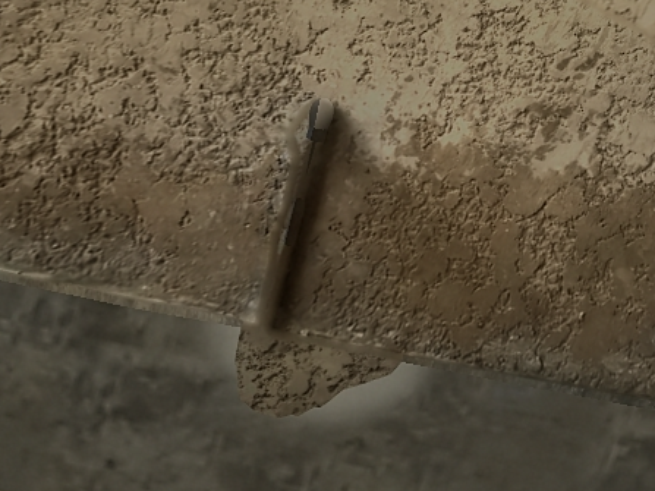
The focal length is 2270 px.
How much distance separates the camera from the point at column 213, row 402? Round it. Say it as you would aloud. Two hundred twenty-eight centimetres
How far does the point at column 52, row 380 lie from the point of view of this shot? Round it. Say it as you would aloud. Two hundred twenty-seven centimetres
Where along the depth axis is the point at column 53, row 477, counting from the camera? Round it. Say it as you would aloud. Two hundred thirty-one centimetres
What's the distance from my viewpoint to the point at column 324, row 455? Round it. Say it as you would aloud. Two hundred thirty centimetres
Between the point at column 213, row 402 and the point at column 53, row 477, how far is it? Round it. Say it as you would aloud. Eighteen centimetres
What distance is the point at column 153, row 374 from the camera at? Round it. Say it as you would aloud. Two hundred twenty-seven centimetres
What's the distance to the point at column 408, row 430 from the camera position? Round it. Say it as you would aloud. Two hundred thirty centimetres
